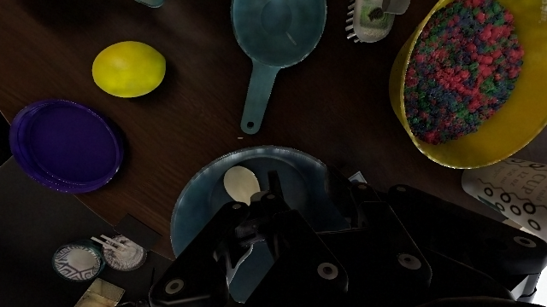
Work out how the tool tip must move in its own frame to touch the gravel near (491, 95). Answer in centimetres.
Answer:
Move the gripper 22.4 centimetres to the right, 5.3 centimetres up and 7.7 centimetres forward.
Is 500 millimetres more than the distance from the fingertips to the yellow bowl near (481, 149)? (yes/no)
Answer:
Yes
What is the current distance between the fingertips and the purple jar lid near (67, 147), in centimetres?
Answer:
I estimate 24.2 centimetres.
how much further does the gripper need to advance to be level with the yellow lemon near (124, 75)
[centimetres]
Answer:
Roughly 5.5 centimetres.
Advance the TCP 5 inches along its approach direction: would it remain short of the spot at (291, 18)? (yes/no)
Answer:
No
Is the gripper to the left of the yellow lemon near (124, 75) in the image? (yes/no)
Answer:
No
